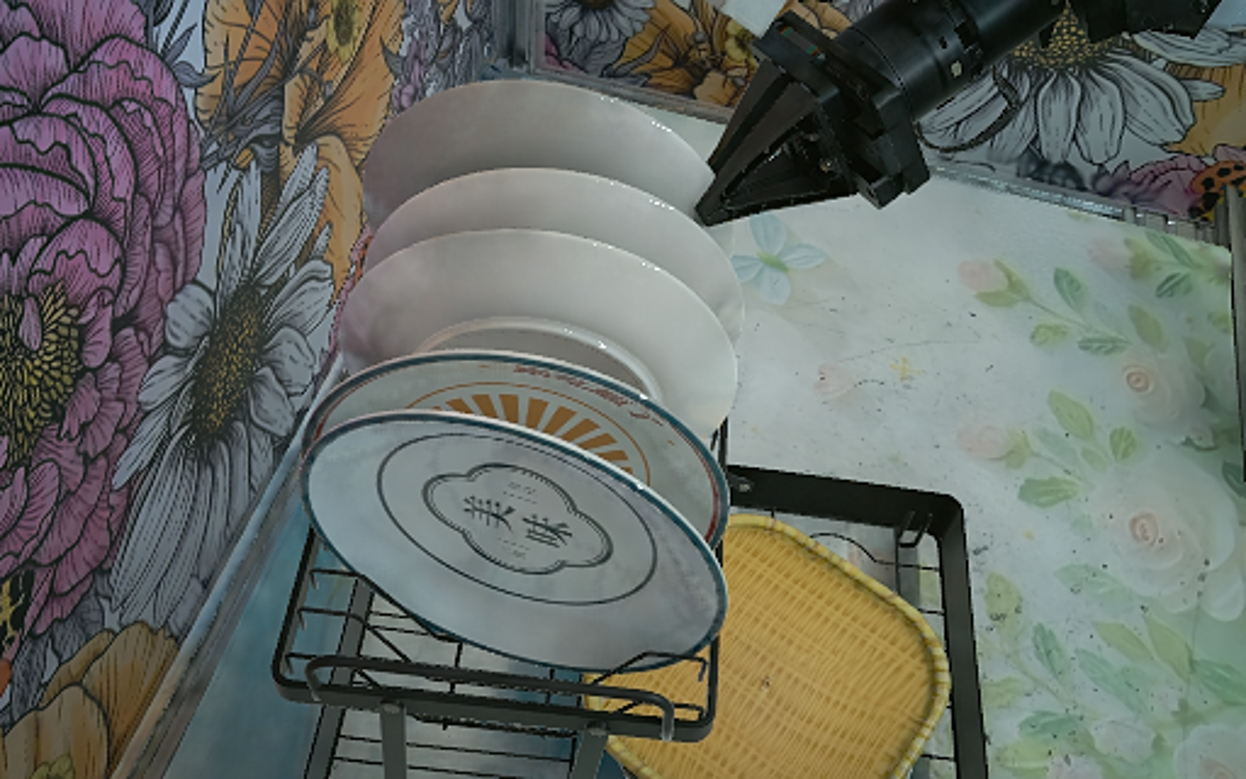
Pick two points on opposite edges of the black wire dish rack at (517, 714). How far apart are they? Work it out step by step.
Real span ≈ 17.0 cm
Edges: (277, 643), (629, 737)
Span in the image = √((629 − 277)² + (737 − 643)²) = 364 px
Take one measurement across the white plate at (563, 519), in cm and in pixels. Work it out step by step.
Real span ≈ 19.7 cm
Edges: (304, 457), (722, 625)
Span in the image = √((722 − 304)² + (625 − 457)²) = 450 px
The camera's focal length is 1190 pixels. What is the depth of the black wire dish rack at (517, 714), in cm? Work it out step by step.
Depth = focal length × real span ÷ span in the image = 1190 × 17.0 ÷ 364 = 55.6 cm
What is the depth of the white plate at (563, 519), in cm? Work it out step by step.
Depth = focal length × real span ÷ span in the image = 1190 × 19.7 ÷ 450 = 52.1 cm
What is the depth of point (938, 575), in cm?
88.6
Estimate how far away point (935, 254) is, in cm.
108.8
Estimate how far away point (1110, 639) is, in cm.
86.5
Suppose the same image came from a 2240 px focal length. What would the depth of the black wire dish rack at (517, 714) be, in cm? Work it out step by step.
Depth = focal length × real span ÷ span in the image = 2240 × 17.0 ÷ 364 = 104.6 cm
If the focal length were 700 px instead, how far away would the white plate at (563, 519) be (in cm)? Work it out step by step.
Depth = focal length × real span ÷ span in the image = 700 × 19.7 ÷ 450 = 30.6 cm
